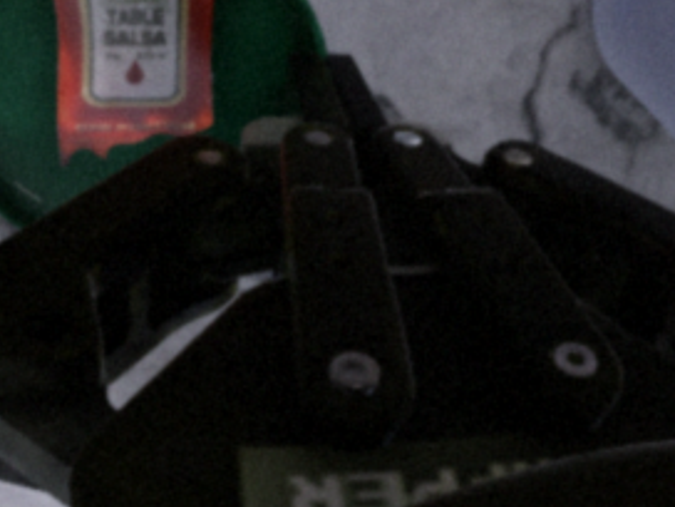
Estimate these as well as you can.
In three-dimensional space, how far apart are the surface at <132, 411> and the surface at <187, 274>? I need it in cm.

5.3 cm

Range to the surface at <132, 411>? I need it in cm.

8.1 cm

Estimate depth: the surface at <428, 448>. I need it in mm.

82 mm

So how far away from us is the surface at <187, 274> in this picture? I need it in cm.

13.2 cm

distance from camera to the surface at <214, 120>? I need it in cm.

17.0 cm

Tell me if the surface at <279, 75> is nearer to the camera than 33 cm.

Yes

